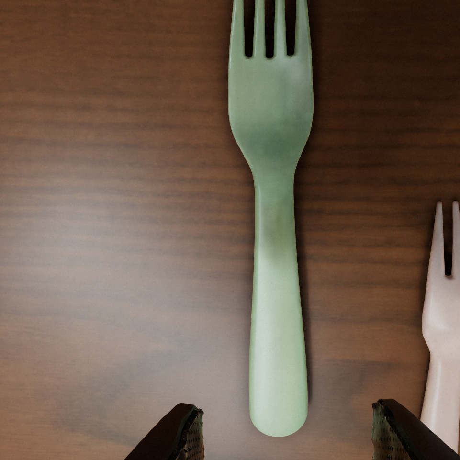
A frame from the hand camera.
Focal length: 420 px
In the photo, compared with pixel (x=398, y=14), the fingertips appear lower.
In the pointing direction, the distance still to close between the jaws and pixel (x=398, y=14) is 6 cm.
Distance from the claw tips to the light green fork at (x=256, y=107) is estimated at 9 cm.
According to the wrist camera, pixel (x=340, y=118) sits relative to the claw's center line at 6 cm up.
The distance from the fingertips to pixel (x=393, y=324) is 8 cm.
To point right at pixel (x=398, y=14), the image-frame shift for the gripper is up.
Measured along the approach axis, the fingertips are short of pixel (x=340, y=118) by 6 cm.
